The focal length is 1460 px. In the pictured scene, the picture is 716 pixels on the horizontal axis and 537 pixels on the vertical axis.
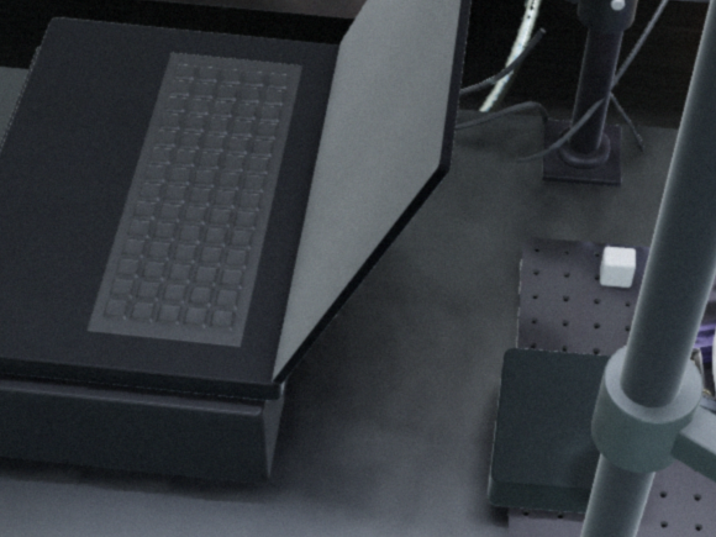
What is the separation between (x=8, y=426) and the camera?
1074mm

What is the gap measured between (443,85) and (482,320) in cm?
35.3

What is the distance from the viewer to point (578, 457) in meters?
1.052

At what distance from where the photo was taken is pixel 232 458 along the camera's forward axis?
1.070 metres

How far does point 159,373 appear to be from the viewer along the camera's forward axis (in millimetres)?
1020

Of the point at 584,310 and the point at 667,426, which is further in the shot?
the point at 584,310

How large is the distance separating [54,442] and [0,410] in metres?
0.049

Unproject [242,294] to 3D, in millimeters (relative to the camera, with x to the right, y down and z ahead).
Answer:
(-83, 19, 1063)

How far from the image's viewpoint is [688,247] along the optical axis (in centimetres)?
56.6

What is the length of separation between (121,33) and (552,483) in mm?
524

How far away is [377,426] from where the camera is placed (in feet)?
3.696

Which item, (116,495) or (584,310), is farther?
(584,310)

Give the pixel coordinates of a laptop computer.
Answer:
[194,263]

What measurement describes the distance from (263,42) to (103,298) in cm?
29.1

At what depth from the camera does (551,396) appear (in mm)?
1086

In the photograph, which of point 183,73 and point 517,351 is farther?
point 183,73

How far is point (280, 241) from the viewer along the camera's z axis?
1.096 metres

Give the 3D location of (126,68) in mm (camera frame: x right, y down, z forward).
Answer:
(-188, -163, 1212)
